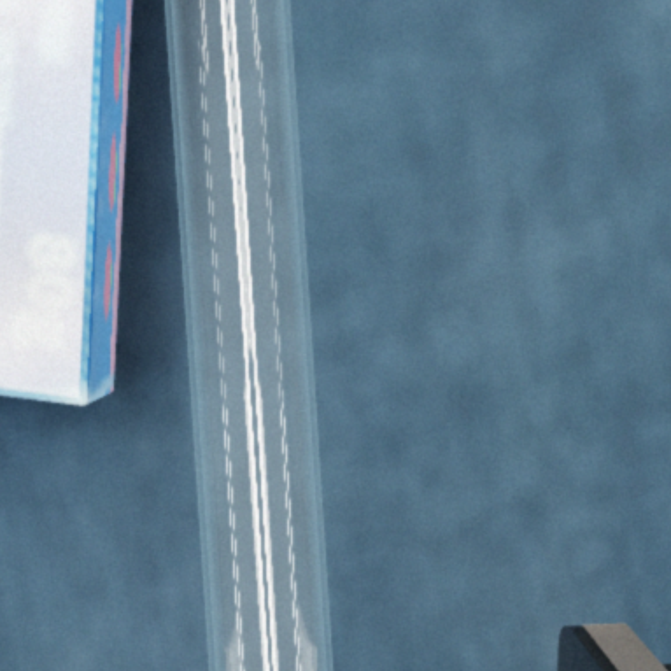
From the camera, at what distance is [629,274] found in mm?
214

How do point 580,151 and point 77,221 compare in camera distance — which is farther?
point 580,151

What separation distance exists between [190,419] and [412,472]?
0.128 feet

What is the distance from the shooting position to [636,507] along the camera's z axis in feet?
0.70

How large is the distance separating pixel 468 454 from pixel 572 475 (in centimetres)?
1.8

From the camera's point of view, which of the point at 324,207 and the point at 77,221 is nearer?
the point at 77,221

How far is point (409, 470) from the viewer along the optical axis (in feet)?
0.69

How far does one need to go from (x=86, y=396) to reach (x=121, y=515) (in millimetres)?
55

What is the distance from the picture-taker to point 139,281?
0.21m

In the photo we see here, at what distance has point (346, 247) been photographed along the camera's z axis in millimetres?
210

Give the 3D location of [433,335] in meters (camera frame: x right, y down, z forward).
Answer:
(0.017, 0.000, 0.211)

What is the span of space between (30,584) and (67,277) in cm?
7.3

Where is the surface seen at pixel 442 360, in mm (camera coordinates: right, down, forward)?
(18, 4, 211)

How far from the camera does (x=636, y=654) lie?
0.14 meters

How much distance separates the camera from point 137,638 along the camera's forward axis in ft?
0.68

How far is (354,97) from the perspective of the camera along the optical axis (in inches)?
8.24

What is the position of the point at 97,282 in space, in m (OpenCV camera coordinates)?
(-0.032, -0.007, 0.162)

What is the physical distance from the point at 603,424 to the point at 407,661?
52 mm

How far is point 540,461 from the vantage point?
0.21 metres

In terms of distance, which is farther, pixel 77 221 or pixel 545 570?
pixel 545 570

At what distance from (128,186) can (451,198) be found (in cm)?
5.5
